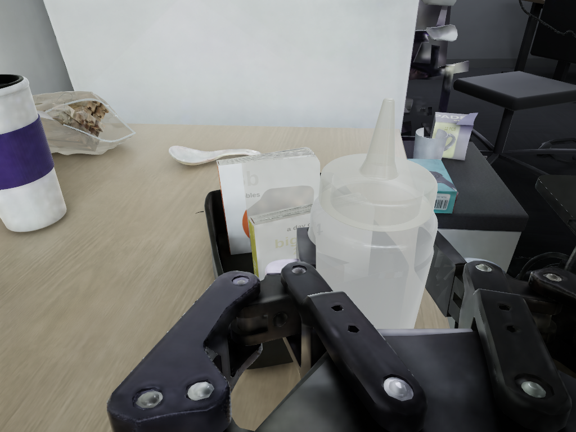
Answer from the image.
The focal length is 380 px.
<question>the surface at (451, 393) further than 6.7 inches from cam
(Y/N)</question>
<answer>N</answer>
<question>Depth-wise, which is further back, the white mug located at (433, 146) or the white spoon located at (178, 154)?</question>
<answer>the white mug</answer>
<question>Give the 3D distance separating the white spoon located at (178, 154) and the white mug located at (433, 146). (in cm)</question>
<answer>approximately 59.0 centimeters</answer>
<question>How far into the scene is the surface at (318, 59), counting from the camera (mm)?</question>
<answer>approximately 718 millimeters</answer>
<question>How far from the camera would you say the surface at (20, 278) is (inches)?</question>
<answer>approximately 15.0 inches</answer>
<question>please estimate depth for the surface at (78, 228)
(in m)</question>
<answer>approximately 0.452 meters</answer>
